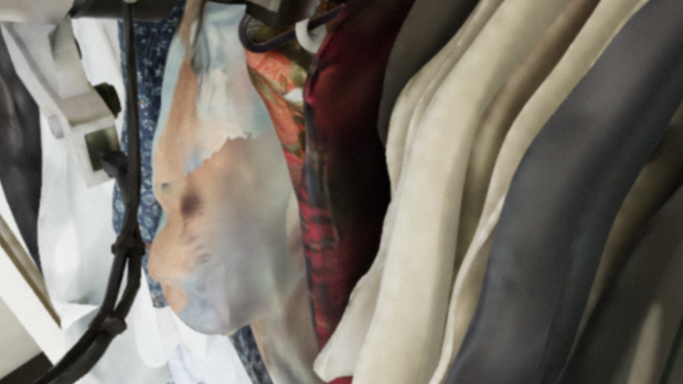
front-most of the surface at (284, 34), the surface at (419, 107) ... surface at (419, 107)
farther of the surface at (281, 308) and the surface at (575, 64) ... surface at (281, 308)
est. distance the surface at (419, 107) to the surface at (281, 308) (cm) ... 34
